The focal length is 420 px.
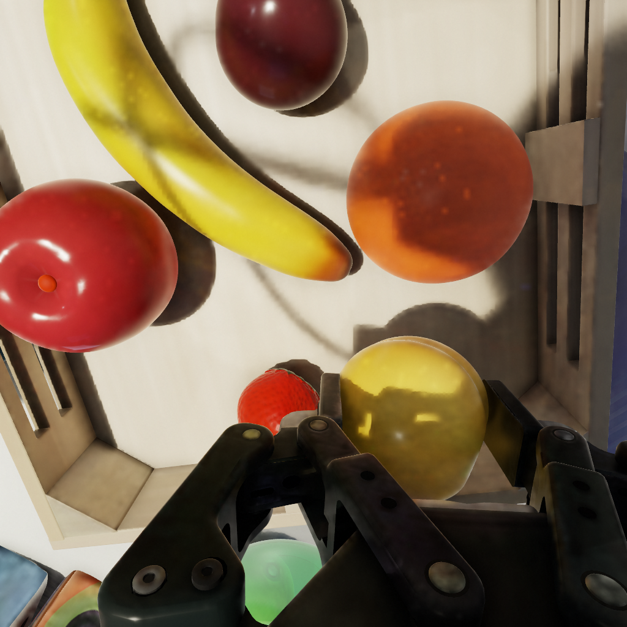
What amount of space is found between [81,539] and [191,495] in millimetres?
181

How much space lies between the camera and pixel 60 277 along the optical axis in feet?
0.524

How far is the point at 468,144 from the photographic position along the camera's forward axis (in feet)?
0.454

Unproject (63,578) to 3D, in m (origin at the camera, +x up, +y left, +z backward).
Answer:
(-0.189, 0.178, -0.302)

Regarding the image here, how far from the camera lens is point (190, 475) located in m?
0.097

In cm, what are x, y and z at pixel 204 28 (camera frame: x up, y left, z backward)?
(12.8, 4.9, -19.0)

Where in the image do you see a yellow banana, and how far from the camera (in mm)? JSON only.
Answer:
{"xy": [135, 99], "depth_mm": 167}

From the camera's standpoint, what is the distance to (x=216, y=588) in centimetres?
6.9

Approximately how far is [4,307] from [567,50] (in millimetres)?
235

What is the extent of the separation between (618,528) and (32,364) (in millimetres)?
245

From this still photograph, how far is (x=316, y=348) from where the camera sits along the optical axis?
23.5 cm

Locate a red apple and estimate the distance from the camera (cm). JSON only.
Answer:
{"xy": [70, 261], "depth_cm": 15.6}

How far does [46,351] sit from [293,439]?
0.179 m

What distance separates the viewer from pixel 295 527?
0.914 feet

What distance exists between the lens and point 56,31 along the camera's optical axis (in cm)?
16.1

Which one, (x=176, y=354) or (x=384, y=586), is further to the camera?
(x=176, y=354)

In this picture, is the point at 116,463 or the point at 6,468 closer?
the point at 116,463

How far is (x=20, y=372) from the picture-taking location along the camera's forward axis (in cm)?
21.4

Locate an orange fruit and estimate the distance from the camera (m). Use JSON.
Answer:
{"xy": [423, 198], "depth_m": 0.141}

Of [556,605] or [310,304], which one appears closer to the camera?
[556,605]
